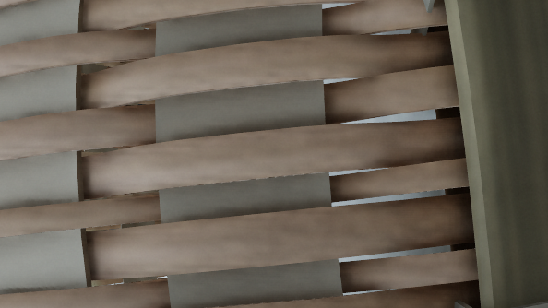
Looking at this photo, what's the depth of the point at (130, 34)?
~2.7 inches

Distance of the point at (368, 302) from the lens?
~2.5 inches

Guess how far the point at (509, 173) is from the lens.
~2.4 inches

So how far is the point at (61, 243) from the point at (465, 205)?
~1.3 inches

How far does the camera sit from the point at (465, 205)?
~2.6 inches

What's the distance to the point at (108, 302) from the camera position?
~2.5 inches

